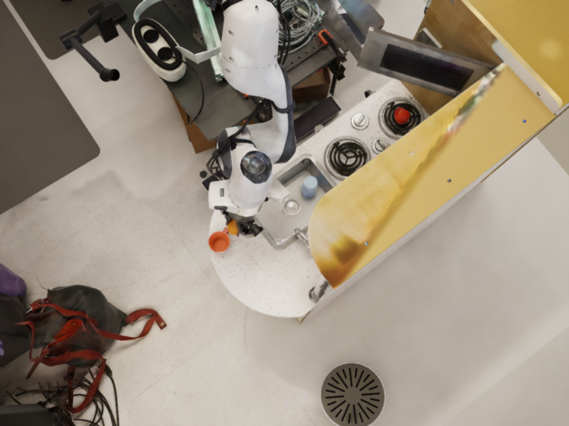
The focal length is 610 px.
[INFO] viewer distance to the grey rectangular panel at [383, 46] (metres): 1.4
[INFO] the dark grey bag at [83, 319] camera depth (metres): 1.9
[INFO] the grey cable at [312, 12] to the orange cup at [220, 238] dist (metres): 0.7
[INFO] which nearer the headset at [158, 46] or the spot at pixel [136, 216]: headset at [158, 46]
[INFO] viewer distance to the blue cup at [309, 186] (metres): 1.7
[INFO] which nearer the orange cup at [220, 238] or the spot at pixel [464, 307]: orange cup at [220, 238]
